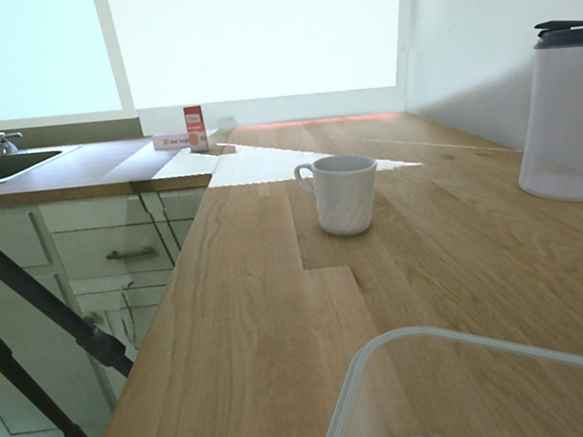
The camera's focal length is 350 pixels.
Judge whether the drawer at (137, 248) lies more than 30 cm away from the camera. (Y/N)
Y
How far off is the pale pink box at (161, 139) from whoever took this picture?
104.2 cm
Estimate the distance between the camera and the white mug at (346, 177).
41.5 cm
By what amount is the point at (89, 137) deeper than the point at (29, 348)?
37.7 cm
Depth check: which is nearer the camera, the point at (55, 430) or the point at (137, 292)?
The point at (137, 292)
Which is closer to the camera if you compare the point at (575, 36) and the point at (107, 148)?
The point at (575, 36)
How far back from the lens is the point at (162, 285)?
89.9 cm
